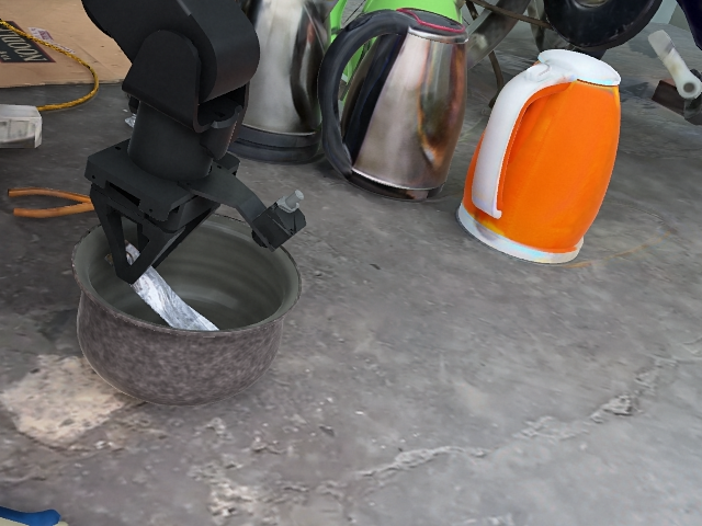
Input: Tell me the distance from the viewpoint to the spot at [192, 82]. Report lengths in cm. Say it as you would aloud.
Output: Forty-six centimetres.
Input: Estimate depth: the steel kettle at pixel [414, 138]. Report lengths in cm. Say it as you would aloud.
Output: Ninety-two centimetres.
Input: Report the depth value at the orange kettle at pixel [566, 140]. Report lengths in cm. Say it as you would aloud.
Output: Eighty-three centimetres.
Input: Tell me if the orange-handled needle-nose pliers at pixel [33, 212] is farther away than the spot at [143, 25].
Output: Yes.
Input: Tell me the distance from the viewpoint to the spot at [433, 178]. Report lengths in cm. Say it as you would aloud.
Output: Ninety-six centimetres.
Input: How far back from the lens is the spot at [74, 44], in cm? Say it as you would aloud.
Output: One hundred seventeen centimetres.
